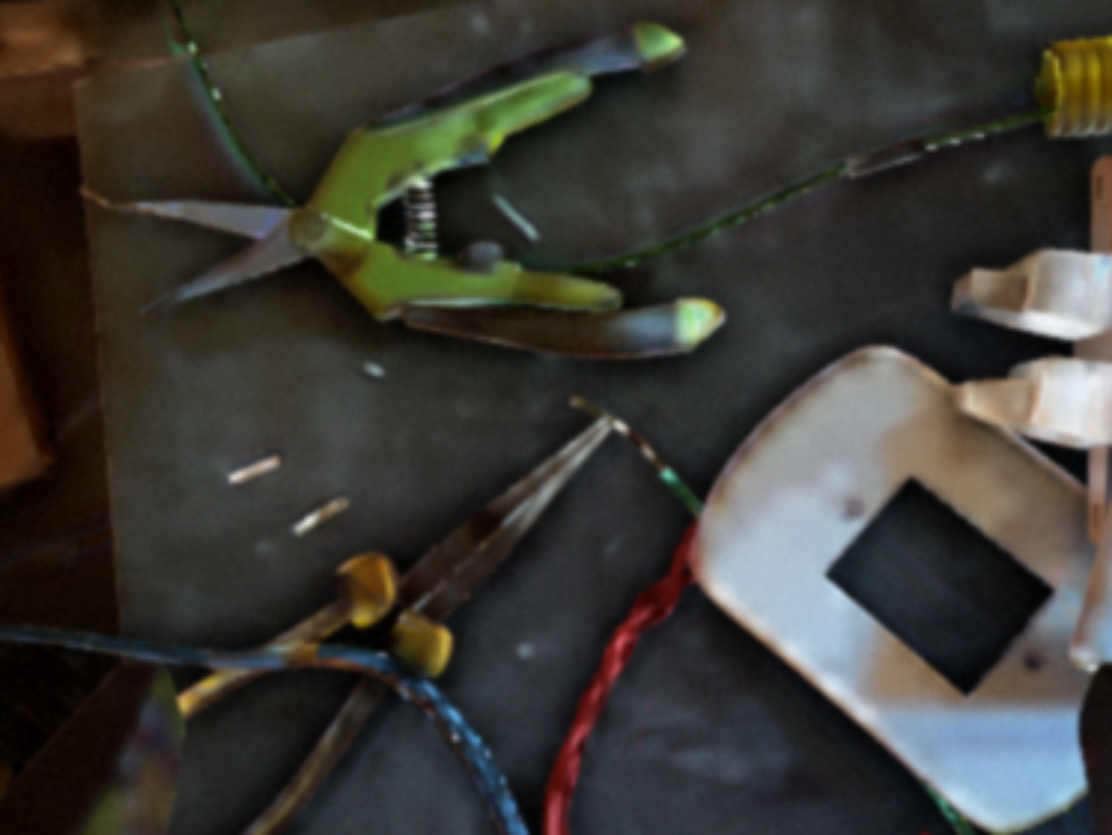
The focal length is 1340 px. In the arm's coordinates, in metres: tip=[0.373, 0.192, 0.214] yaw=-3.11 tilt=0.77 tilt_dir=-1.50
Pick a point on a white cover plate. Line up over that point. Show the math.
White cover plate: at (842, 421)
Where the gripper would land: (646, 549)
Error right in the picture ~ 0.051 m
Error up in the picture ~ 0.034 m
Picture right, in the arm's axes = (cos(yaw), sin(yaw)) = (cos(-3.11), sin(-3.11)) = (-1.000, -0.032)
Picture up, in the arm's axes = (-sin(yaw), cos(yaw)) = (0.032, -1.000)
Move = error right * picture right + error up * picture up = 0.051 * (-1.000, -0.032) + 0.034 * (0.032, -1.000) = (-0.050, -0.036) m
Goal = tip + move = (0.373, 0.192) + (-0.050, -0.036) = (0.323, 0.156) m
Distance to move = sqrt((-0.050)**2 + (-0.036)**2) = 0.062 m
Lined up before moving (within 0.02 m)? 0.062 >= 0.02, so no
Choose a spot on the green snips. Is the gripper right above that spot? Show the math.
Green snips: at (400, 144)
Where the gripper would land: (646, 549)
Error right in the picture ~ -0.066 m
Error up in the picture ~ 0.108 m
Picture right, in the arm's axes = (cos(yaw), sin(yaw)) = (cos(-3.11), sin(-3.11)) = (-1.000, -0.032)
Picture up, in the arm's axes = (-sin(yaw), cos(yaw)) = (0.032, -1.000)
Move = error right * picture right + error up * picture up = -0.066 * (-1.000, -0.032) + 0.108 * (0.032, -1.000) = (0.069, -0.106) m
Goal = tip + move = (0.373, 0.192) + (0.069, -0.106) = (0.442, 0.086) m
Distance to move = sqrt(0.069**2 + (-0.106)**2) = 0.126 m
Lined up (within 0.02 m)? 0.126 >= 0.02, so no
